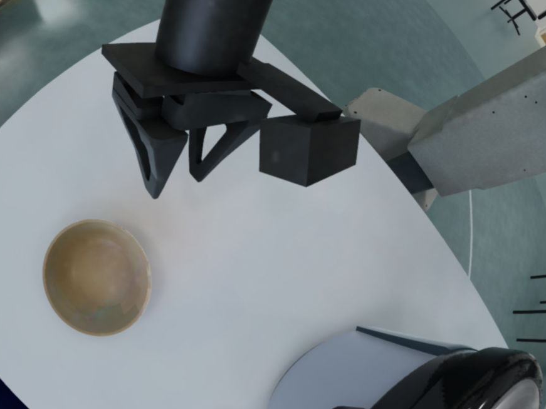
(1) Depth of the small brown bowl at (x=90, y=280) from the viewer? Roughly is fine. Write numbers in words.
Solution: Twenty-seven centimetres.
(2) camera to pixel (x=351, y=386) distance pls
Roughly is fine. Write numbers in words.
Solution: Twenty-three centimetres.
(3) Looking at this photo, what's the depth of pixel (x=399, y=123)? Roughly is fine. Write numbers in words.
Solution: Eighty-eight centimetres.
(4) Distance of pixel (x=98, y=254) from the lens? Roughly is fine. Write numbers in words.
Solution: Twenty-eight centimetres.
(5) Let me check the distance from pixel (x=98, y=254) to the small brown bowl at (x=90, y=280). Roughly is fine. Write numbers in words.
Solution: Three centimetres.
